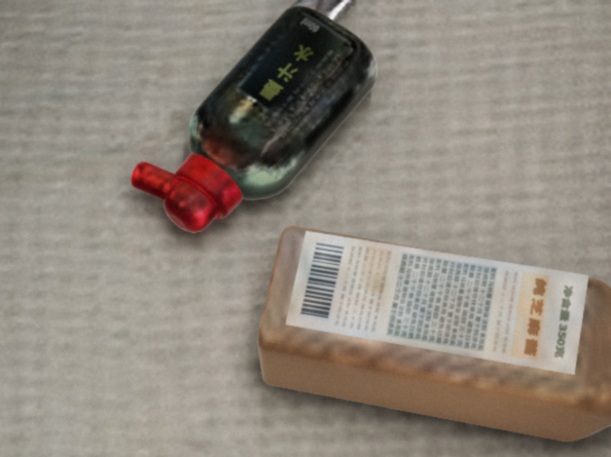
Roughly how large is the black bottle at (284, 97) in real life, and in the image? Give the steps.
True size ~ 8.2 cm
Edge pixels: (223, 169), (345, 28)
Size in the image = sqrt((345 - 223)**2 + (169 - 28)**2) = 186 px
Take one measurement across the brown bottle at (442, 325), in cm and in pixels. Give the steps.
True size ~ 6.8 cm
Edge pixels: (428, 415), (455, 253)
Size in the image = sqrt((455 - 428)**2 + (415 - 253)**2) = 164 px
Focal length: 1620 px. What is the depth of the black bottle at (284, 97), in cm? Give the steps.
Distance from the camera = focal length * true size / size in the image = 1620 * 8.2 / 186 = 71.4 cm
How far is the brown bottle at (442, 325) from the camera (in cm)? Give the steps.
Distance from the camera = focal length * true size / size in the image = 1620 * 6.8 / 164 = 67.2 cm
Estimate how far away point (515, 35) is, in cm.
72.0
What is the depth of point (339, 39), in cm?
68.6
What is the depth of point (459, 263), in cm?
61.9
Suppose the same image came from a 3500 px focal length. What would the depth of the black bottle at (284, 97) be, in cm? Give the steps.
Distance from the camera = focal length * true size / size in the image = 3500 * 8.2 / 186 = 154.3 cm
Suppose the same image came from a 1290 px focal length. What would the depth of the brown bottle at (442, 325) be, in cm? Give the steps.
Distance from the camera = focal length * true size / size in the image = 1290 * 6.8 / 164 = 53.5 cm
